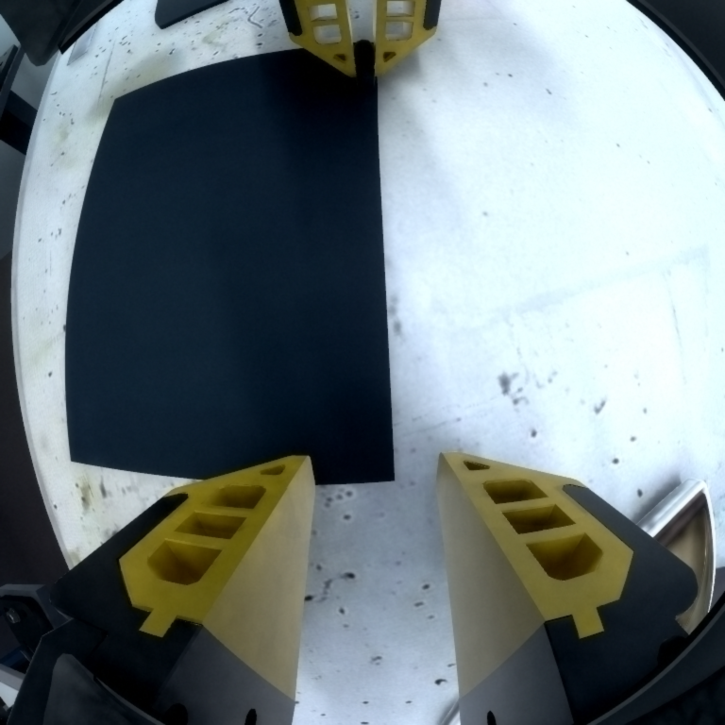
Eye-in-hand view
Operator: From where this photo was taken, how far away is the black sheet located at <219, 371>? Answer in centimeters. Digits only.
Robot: 13.3
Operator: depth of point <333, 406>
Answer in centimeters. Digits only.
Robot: 13.0
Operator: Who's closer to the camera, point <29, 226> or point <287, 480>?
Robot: point <287, 480>
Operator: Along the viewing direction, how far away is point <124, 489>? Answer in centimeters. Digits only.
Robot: 13.4
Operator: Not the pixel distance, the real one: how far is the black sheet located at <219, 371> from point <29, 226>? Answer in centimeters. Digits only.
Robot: 17.9
